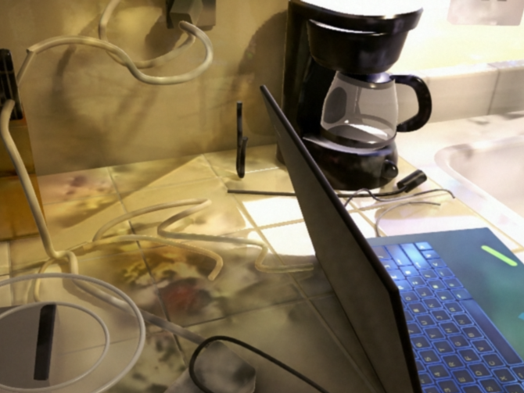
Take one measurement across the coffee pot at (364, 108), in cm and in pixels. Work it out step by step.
Real size ≈ 15.4 cm
Edge pixels: (323, 110), (431, 110)
Size in the image = 431 - 323 = 108 px
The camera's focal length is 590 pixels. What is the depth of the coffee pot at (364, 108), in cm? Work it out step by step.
Distance = focal length * real size / size in the image = 590 * 15.4 / 108 = 84.1 cm
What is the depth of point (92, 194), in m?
0.836
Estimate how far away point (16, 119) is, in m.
0.639
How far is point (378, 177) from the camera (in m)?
0.851
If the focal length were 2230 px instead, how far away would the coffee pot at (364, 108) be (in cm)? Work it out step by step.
Distance = focal length * real size / size in the image = 2230 * 15.4 / 108 = 318.0 cm
